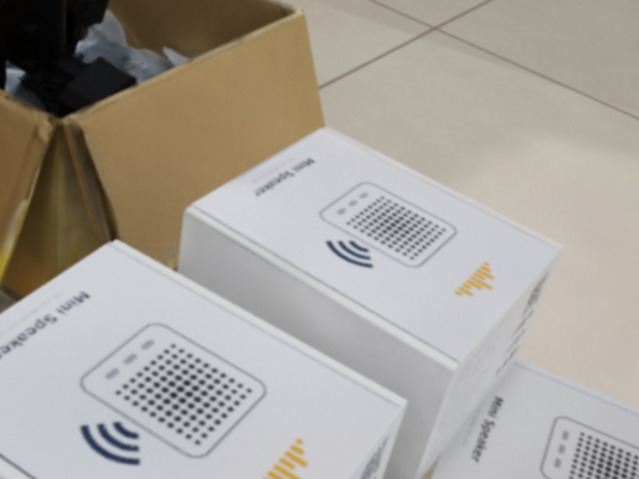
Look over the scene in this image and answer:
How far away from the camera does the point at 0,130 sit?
665mm

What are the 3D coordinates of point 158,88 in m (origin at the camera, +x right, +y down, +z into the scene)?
(-0.125, -0.117, 0.720)

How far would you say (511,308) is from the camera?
45.8cm

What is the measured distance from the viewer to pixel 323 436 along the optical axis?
0.367 meters

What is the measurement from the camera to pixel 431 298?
0.447 metres

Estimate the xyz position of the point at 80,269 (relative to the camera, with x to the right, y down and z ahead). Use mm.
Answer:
(-108, 14, 419)

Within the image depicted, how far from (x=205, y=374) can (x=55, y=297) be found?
0.077 metres

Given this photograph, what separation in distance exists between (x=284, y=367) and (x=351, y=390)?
3.0 centimetres

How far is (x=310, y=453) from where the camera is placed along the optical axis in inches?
14.14

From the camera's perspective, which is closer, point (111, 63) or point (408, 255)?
point (408, 255)

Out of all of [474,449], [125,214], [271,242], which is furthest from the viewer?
[125,214]

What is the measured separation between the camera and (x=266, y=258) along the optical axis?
1.474 feet

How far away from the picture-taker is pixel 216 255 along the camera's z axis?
468 millimetres

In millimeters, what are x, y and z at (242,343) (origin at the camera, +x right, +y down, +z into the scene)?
(-33, 44, 400)

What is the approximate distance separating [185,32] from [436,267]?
0.572m

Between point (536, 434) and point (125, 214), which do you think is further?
point (125, 214)

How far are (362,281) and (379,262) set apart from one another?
0.018 m

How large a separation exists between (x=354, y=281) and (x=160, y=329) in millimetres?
99

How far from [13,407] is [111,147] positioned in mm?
360

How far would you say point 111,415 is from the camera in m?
0.357

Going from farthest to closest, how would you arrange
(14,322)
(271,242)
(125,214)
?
(125,214) > (271,242) > (14,322)

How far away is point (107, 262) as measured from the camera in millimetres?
427

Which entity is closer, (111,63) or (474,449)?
(474,449)
